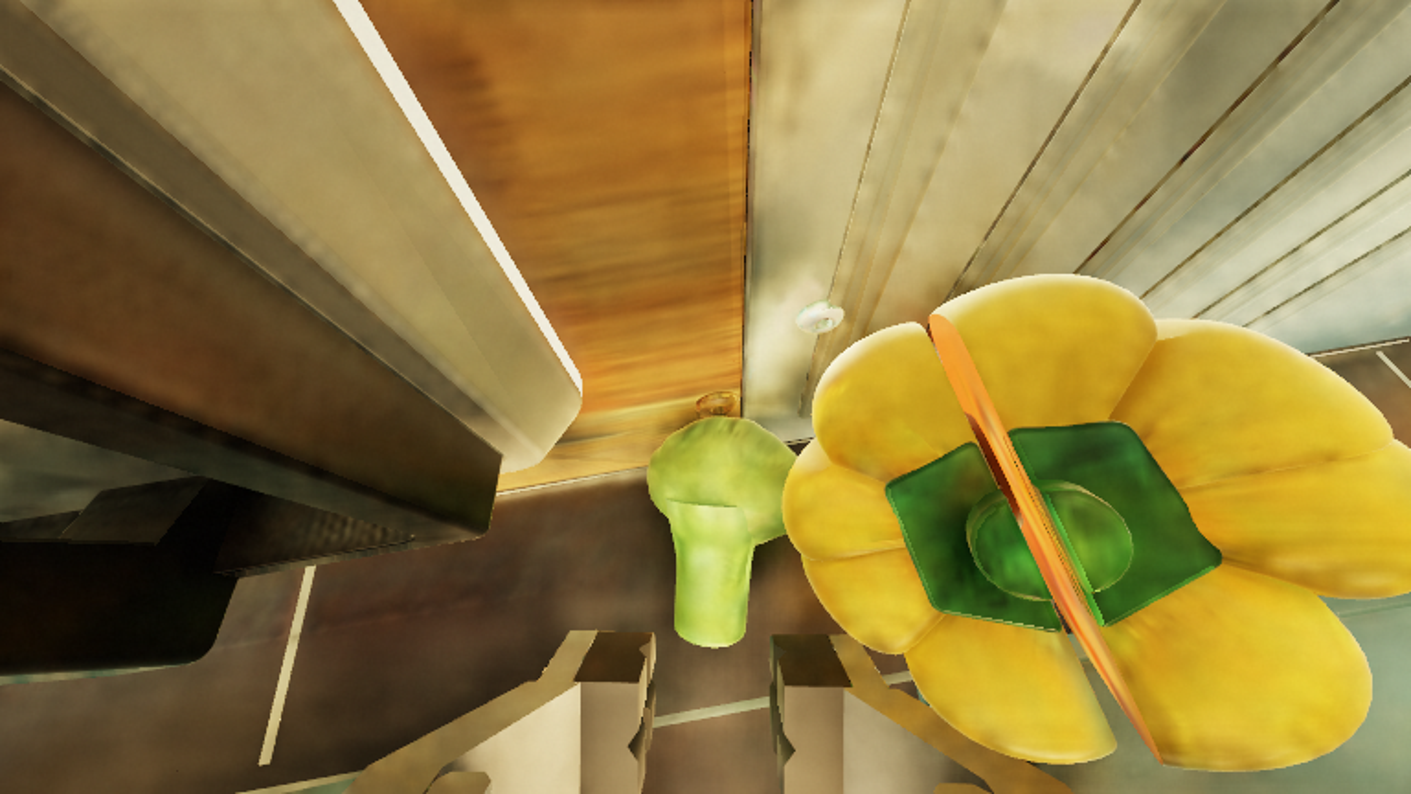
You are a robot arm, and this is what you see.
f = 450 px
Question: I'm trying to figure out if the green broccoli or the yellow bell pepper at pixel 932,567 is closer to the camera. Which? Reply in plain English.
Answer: Going with the yellow bell pepper.

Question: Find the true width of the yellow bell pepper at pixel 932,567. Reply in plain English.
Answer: Just about 20mm.

